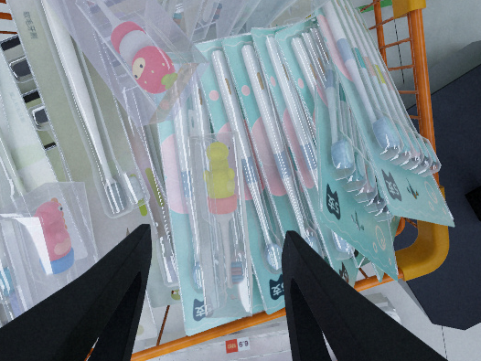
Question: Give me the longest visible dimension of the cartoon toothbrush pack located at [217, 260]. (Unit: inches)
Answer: 4.8 in

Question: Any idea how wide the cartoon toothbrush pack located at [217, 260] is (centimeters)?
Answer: 3.6 cm

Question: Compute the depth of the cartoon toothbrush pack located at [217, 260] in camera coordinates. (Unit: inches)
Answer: 8.1 in

